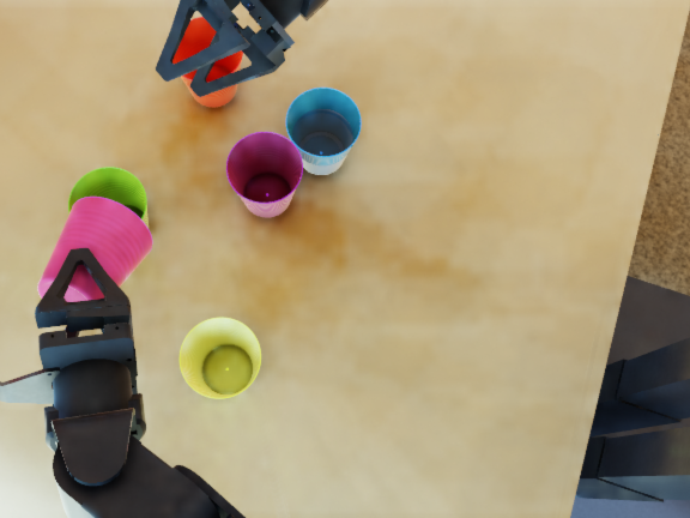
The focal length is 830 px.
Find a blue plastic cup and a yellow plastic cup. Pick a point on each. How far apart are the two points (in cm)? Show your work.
Blue plastic cup: pixel (321, 125), depth: about 87.7 cm
Yellow plastic cup: pixel (213, 371), depth: about 85.3 cm
Gap in the image plane: about 27.8 cm
Depth gap = 87.7 - 85.3 = 2.4 cm
Straight-line distance = sqrt(gap in the image plane^2 + depth gap^2) = sqrt(27.8^2 + 2.4^2) = 27.9 cm
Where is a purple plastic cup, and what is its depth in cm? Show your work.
Pixel: (254, 156)
Edge pixels: (245, 206), (281, 134)
Apparent size = sqrt((281 - 245)^2 + (206 - 134)^2) = 80 px
True size: about 8.5 cm
Depth = focal length * true size / apparent size = 830 * 8.5 / 80 = 88.2 cm
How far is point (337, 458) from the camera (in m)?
0.834
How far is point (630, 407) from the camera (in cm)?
98.0
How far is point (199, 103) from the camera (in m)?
0.931
